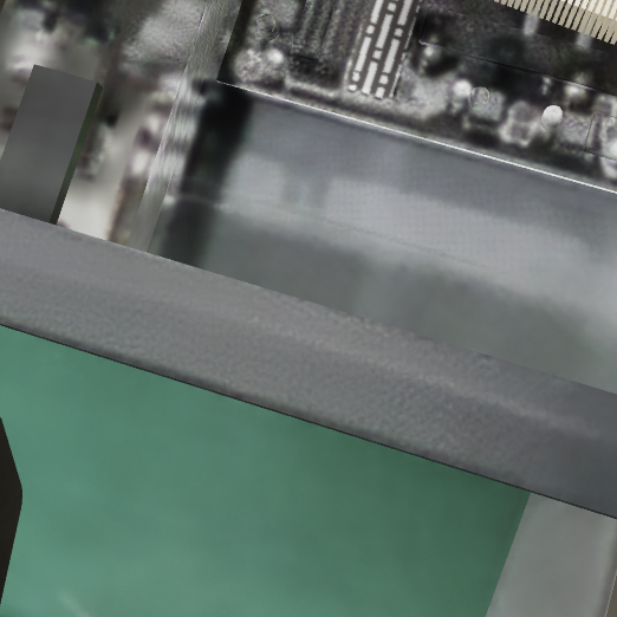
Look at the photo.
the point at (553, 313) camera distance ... 33.5 cm
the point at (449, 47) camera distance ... 31.7 cm
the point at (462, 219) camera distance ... 34.0 cm
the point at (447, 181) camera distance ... 34.2 cm
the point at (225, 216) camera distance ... 34.8 cm
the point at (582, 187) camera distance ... 33.7 cm
